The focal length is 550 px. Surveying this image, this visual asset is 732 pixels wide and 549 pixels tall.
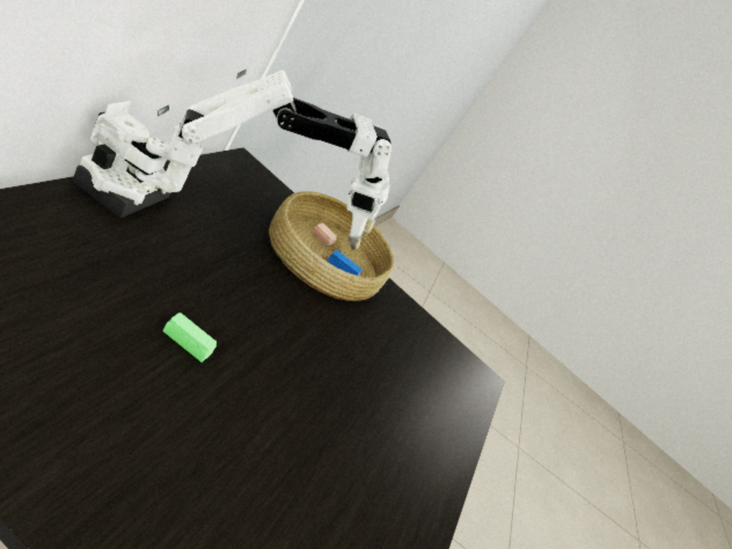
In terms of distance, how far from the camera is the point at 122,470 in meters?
0.47

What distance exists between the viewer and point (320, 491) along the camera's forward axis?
1.869 ft

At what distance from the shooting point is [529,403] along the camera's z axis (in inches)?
96.11

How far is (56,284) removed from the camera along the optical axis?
57.4 cm

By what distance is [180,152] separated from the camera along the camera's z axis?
2.244 ft

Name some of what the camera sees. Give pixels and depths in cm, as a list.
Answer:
- green toy brick (195, 338): 59.7 cm

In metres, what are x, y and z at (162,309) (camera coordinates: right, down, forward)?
(-0.234, 0.041, 0.629)

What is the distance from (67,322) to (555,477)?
204.9 cm

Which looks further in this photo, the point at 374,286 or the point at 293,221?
the point at 293,221

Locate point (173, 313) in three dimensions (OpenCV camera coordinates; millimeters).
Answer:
(-224, 45, 634)

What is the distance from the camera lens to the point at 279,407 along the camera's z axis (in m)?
0.62

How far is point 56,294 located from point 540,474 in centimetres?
198.1

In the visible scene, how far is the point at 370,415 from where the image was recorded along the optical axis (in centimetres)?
69.4

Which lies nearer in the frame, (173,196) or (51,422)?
(51,422)

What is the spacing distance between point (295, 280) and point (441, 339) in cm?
27.6

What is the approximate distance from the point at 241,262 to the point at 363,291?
0.19 m

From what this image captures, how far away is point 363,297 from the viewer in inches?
33.61
